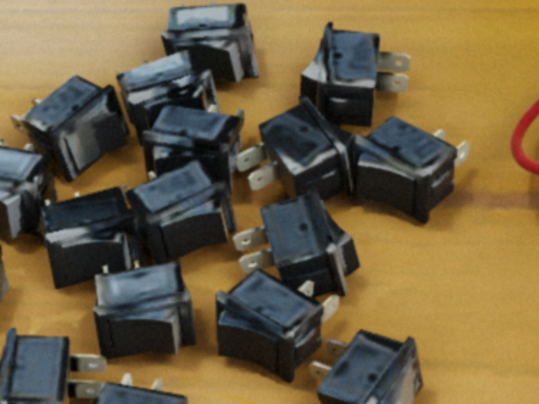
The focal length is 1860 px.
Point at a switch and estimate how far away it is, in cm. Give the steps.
Position in the image: (324, 245)
Edges: (274, 204), (317, 296)
Apparent span = √((317 - 274)² + (296 - 204)²) = 102 px
Real span ≈ 2.3 cm
Distance = focal length × real span / apparent span = 1860 × 2.3 / 102 = 41.9 cm
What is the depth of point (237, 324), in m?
0.39
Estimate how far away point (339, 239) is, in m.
0.41
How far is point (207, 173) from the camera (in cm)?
41.9
